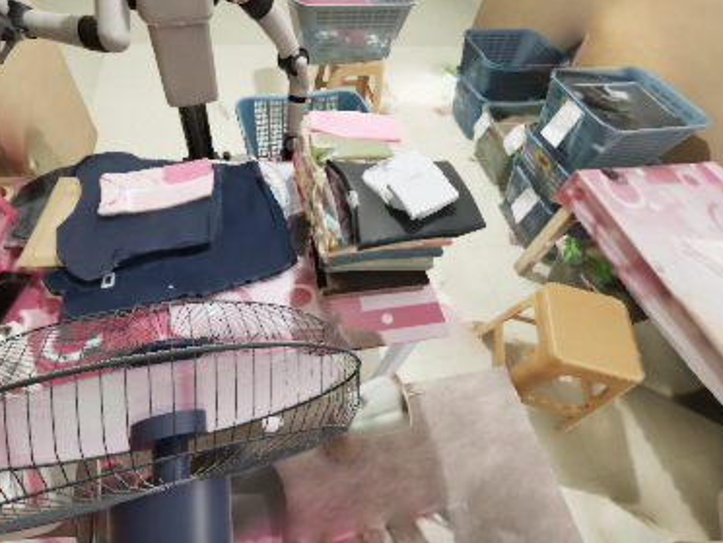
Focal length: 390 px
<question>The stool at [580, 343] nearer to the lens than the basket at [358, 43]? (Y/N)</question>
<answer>Y</answer>
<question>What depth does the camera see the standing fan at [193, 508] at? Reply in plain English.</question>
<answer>That's 39.7 centimetres.</answer>
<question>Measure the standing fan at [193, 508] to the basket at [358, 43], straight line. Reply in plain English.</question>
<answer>Somewhere around 199.6 centimetres.</answer>
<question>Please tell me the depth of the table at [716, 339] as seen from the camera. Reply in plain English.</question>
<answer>Close to 119.8 centimetres.</answer>
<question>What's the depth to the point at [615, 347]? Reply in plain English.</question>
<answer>About 129.5 centimetres from the camera.</answer>
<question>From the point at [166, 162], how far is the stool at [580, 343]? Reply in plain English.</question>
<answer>137.9 centimetres or so.</answer>
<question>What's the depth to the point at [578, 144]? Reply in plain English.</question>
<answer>It's 158.9 centimetres away.</answer>
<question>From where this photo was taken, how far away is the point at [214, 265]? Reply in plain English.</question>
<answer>99.5 centimetres from the camera.</answer>
